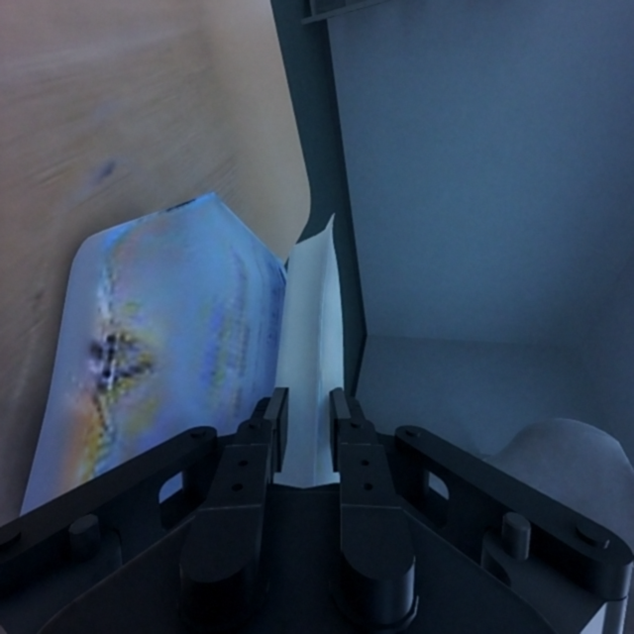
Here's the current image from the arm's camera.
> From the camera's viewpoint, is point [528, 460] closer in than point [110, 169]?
no
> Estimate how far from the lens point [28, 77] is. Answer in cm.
14.6
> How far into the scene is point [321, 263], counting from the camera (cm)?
15.4
